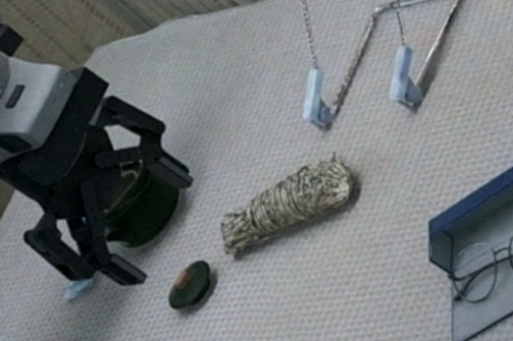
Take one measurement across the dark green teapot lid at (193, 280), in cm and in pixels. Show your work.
Physical span ≈ 5.9 cm
Edge pixels: (175, 309), (206, 262)
Span in the image = √((206 - 175)² + (309 - 262)²) = 56 px
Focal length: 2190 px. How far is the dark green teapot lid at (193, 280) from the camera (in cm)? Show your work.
Depth = focal length · physical span / span in the image = 2190 · 5.9 / 56 = 230.7 cm
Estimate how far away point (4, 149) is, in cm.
166.3
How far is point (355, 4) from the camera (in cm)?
252.0
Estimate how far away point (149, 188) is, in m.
2.48
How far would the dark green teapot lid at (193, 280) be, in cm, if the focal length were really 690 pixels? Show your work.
Depth = focal length · physical span / span in the image = 690 · 5.9 / 56 = 72.7 cm
